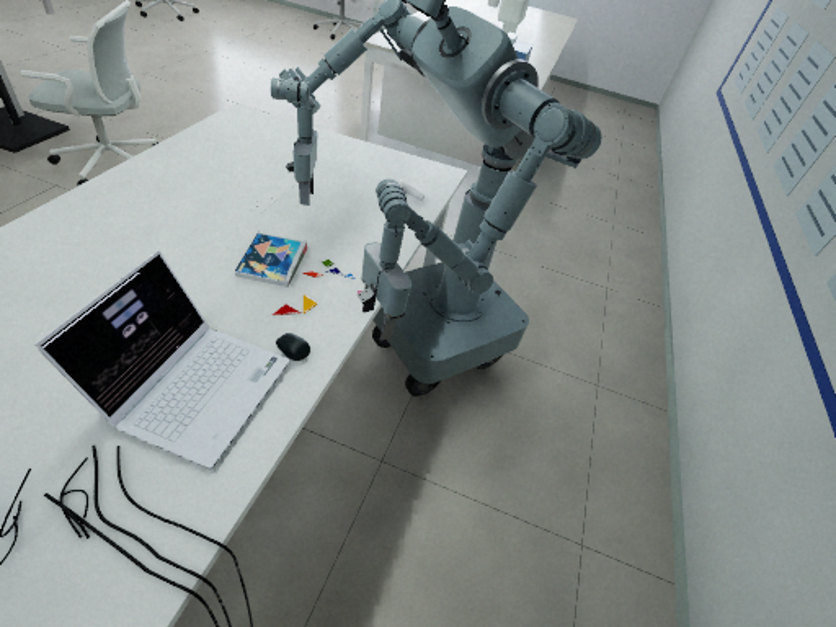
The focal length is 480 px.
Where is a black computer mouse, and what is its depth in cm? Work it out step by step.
Location: (294, 348)
Edges: (282, 335), (305, 358)
Span in the image = √((305 − 282)² + (358 − 335)²) = 33 px
Physical span ≈ 8.6 cm
Distance = focal length × physical span ÷ span in the image = 480 × 8.6 ÷ 33 = 125.1 cm
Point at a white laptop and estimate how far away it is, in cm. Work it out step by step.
Location: (136, 379)
Edges: (91, 302), (242, 427)
Span in the image = √((242 − 91)² + (427 − 302)²) = 196 px
Physical span ≈ 39.6 cm
Distance = focal length × physical span ÷ span in the image = 480 × 39.6 ÷ 196 = 97.0 cm
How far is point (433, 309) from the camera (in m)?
1.984
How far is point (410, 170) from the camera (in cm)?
200.7
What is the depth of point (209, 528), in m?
0.907
